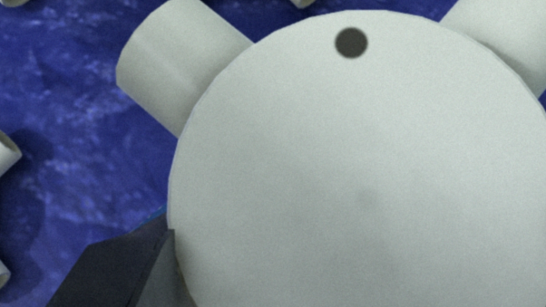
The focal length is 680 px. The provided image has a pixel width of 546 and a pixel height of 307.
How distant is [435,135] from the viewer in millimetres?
111

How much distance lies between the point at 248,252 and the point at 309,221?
1.1 centimetres

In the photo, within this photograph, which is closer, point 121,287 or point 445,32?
point 121,287

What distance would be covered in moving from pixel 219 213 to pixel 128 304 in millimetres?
27

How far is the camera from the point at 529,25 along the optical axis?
12.3 centimetres

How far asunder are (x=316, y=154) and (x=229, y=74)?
20mm

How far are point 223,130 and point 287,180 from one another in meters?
0.014

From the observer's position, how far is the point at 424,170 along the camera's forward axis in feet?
0.360

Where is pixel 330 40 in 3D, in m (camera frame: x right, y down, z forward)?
(0.010, -0.019, 0.115)

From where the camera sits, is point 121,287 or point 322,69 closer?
point 121,287

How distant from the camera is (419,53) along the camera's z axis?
11.3 centimetres

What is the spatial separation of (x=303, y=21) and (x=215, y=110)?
0.071ft

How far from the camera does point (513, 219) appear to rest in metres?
0.107

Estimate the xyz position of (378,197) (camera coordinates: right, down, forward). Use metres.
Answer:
(0.017, 0.007, 0.110)

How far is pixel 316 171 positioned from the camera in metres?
0.111

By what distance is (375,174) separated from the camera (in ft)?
0.362

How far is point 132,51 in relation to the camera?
0.426 ft

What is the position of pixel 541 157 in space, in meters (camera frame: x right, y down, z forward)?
(0.044, 0.001, 0.109)

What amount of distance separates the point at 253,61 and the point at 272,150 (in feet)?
0.053

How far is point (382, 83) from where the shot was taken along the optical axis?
113 millimetres
